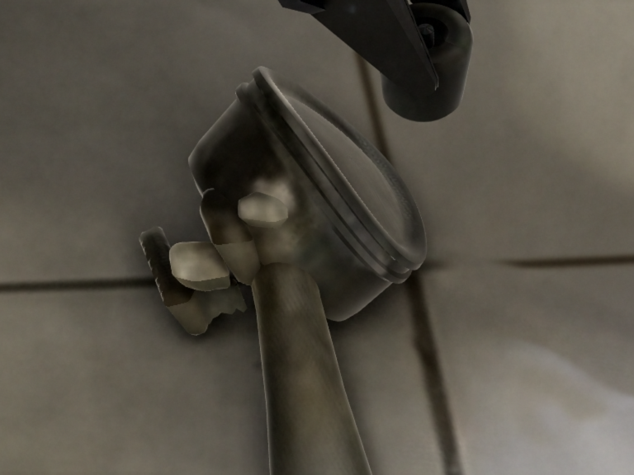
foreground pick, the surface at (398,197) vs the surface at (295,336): the surface at (295,336)
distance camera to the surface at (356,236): 32.6 centimeters
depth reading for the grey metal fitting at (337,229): 32.3 centimeters
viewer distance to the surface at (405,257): 33.7 centimeters
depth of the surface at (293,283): 32.6 centimeters
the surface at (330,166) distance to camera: 31.9 centimeters
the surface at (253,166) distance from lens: 32.6 centimeters
